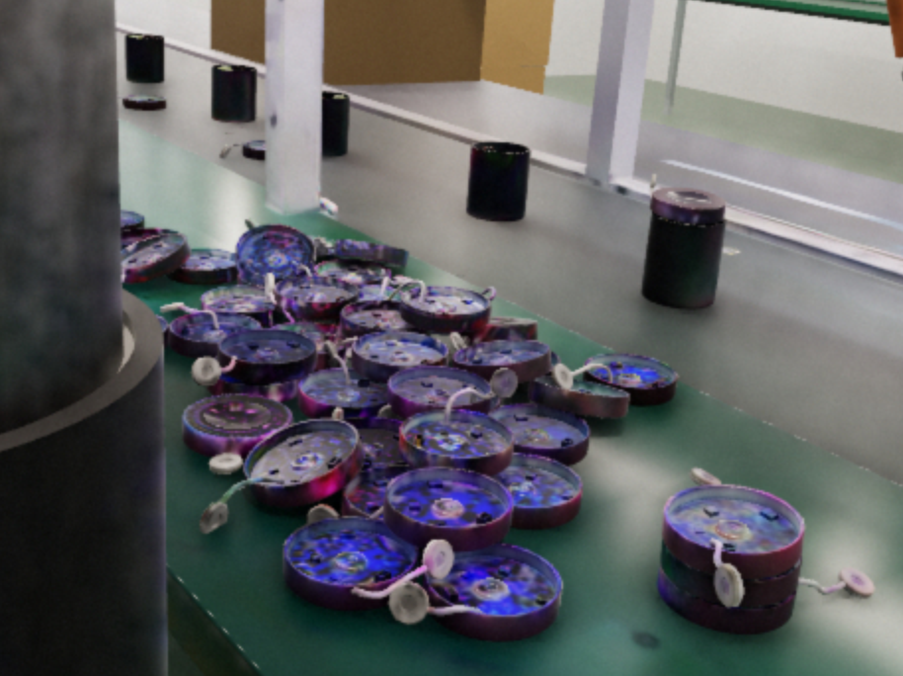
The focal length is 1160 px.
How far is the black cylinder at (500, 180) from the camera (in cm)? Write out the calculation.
True size: about 6.0 cm
Endpoints: (468, 178), (527, 183)
Size in pixels = sqrt((527 - 468)^2 + (183 - 178)^2) = 59 px
Depth = focal length * true size / size in pixels = 1160 * 6.0 / 59 = 118.0 cm
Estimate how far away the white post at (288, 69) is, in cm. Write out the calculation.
True size: about 5.4 cm
Endpoints: (265, 69), (322, 70)
Size in pixels = sqrt((322 - 265)^2 + (70 - 69)^2) = 57 px
Depth = focal length * true size / size in pixels = 1160 * 5.4 / 57 = 109.9 cm
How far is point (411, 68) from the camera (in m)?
2.011
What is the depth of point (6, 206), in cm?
23.2
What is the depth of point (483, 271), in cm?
101.2
